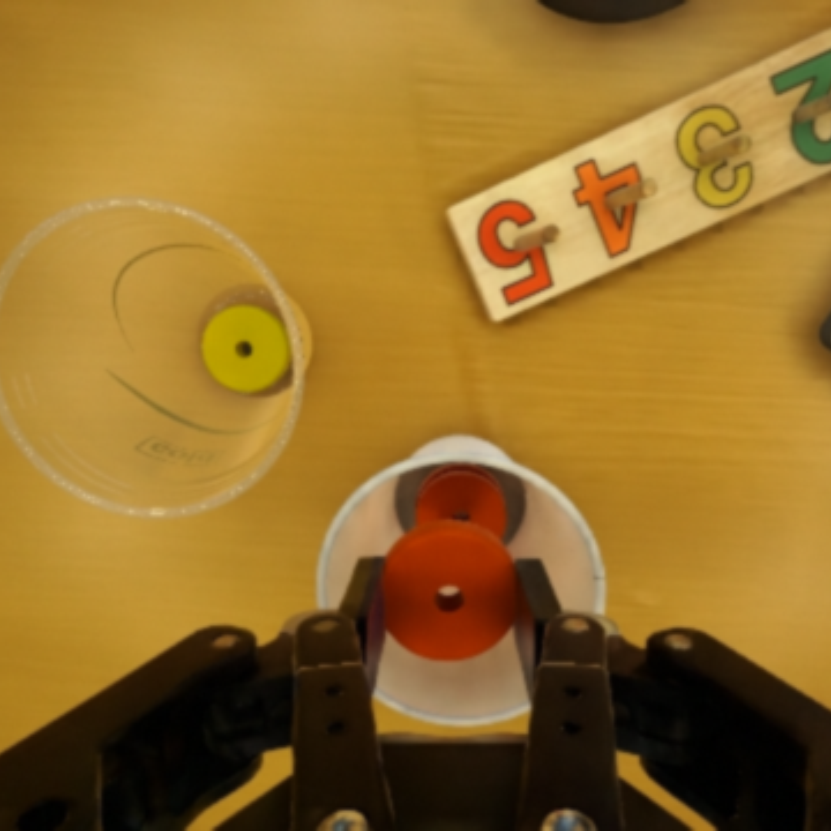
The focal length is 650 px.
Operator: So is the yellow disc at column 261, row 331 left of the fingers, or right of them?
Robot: The yellow disc at column 261, row 331? left.
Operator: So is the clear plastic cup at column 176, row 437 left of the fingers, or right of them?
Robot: The clear plastic cup at column 176, row 437? left.
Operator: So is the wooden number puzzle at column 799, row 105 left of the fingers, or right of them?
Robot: The wooden number puzzle at column 799, row 105? right.
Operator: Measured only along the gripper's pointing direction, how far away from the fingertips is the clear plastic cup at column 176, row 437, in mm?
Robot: Still 75 millimetres.
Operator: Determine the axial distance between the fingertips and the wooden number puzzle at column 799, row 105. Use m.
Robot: Roughly 0.120 metres ahead of the tips.
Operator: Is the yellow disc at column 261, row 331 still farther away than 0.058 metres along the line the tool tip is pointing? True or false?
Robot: true
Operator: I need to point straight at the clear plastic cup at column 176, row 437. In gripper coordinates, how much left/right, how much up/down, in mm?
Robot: It's 102 millimetres left and 26 millimetres up.
